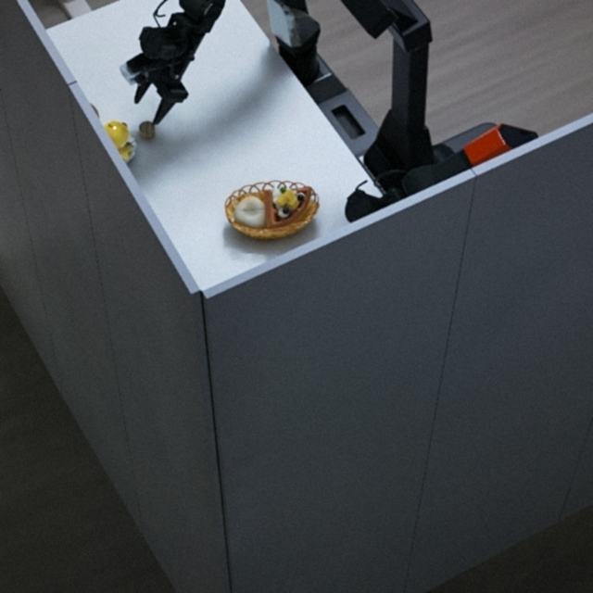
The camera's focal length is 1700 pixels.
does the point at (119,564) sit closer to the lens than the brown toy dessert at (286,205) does No
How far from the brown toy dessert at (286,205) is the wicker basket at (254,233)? 0.3 feet
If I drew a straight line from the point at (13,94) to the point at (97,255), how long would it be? 1.1 feet
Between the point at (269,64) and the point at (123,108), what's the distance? 1.0 feet
